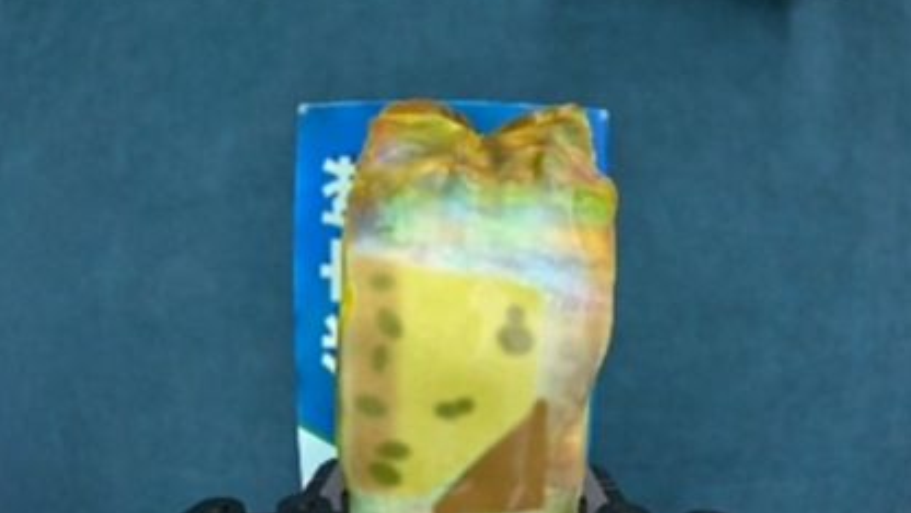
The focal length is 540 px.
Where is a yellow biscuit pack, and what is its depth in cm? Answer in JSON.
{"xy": [476, 305], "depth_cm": 10.8}
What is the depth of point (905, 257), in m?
0.20
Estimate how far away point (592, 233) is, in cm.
10.4
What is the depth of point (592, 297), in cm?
10.6
